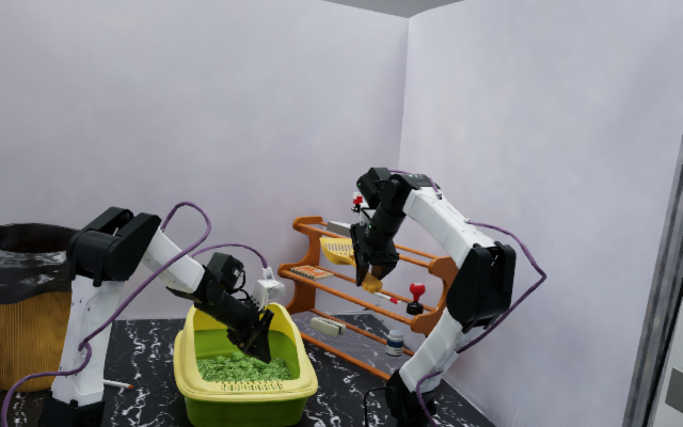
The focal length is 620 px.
[INFO] measured depth of the litter scoop near column 347, row 258: 136 cm
[INFO] measured depth of the orange booklet near column 320, row 275: 174 cm
[INFO] measured depth of the stapler near column 333, row 327: 169 cm
[INFO] measured depth of the point at column 238, row 74: 170 cm
[INFO] measured depth of the point at column 44, row 424: 95 cm
[INFO] measured depth of the point at column 91, row 119: 159 cm
[INFO] distance between the point at column 91, row 119 and the stapler near column 333, row 327: 83 cm
[INFO] the point at column 333, row 368 behind the point at column 417, row 183 (depth): 41 cm
